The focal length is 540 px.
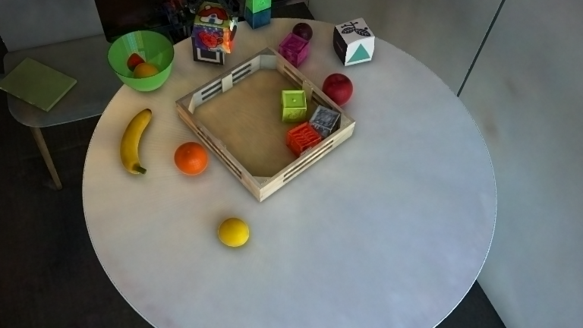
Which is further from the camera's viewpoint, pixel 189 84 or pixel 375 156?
pixel 189 84

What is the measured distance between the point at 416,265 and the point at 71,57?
5.550ft

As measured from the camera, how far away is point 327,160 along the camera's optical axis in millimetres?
1225

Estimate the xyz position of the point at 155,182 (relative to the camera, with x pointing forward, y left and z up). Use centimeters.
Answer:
(116.8, 29.4, -4.0)

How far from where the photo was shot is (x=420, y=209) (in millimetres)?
1170

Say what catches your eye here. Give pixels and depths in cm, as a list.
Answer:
- yellow banana [126, 148]: 116.7 cm
- green bowl [119, 50]: 129.0 cm
- wooden tray [230, 110]: 127.8 cm
- green rectangular slab [27, 76]: 209.4 cm
- leaf picture cube [353, 36]: 132.5 cm
- dark blue block [264, 17]: 142.2 cm

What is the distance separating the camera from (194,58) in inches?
53.24

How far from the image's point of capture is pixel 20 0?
2036mm

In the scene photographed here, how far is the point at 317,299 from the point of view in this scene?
1.050m

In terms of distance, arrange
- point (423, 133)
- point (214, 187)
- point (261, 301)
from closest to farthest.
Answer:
point (261, 301) < point (214, 187) < point (423, 133)

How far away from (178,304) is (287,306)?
8.14 inches

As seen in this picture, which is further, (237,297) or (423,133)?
(423,133)

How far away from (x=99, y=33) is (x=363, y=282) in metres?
1.698

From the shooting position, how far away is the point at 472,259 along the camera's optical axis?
111.4 centimetres

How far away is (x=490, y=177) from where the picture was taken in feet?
4.022

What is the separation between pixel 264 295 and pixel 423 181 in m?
0.440

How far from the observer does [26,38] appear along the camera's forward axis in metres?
2.157

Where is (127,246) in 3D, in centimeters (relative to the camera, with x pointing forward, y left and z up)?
(108.6, 32.9, -16.5)
